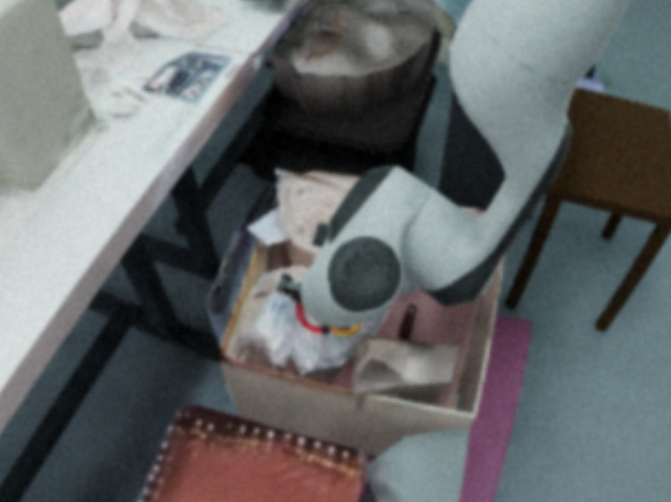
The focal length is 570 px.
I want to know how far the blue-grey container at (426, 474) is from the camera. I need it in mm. 769 millimeters
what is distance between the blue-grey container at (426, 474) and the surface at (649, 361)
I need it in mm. 865 millimeters
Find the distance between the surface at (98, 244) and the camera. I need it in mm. 600 millimeters
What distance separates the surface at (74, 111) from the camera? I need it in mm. 667 millimeters
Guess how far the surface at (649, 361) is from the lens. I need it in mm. 1314 millimeters
